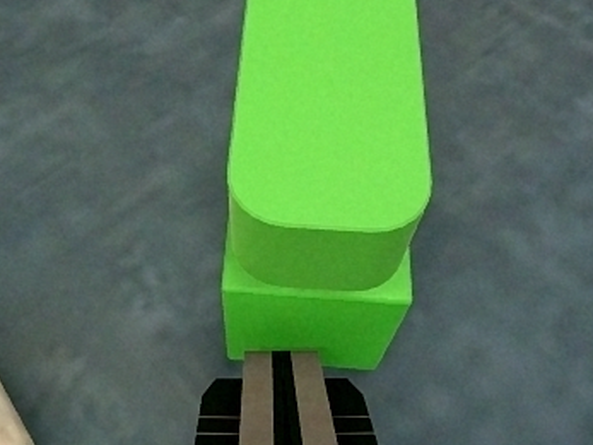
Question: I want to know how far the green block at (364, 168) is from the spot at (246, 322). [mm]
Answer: 39 millimetres.

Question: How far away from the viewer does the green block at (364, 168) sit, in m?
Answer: 0.090 metres.

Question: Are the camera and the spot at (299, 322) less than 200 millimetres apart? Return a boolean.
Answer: True

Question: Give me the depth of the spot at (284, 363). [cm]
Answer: 11.0 centimetres.

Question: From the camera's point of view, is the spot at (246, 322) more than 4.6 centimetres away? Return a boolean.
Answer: True

